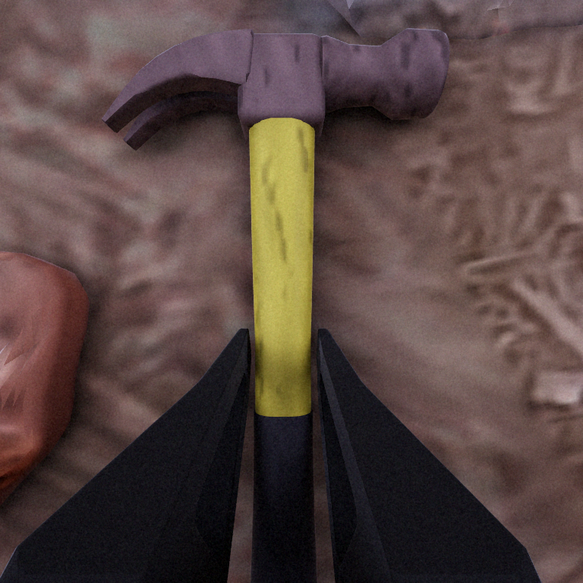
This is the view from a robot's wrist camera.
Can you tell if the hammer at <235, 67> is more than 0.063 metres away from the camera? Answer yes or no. Yes.
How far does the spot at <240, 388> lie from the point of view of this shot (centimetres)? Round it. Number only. 10
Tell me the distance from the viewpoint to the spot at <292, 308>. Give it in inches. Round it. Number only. 4
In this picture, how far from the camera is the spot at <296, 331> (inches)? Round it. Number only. 4
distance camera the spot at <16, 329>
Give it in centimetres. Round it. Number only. 10
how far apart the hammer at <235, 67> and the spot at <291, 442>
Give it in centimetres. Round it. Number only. 12
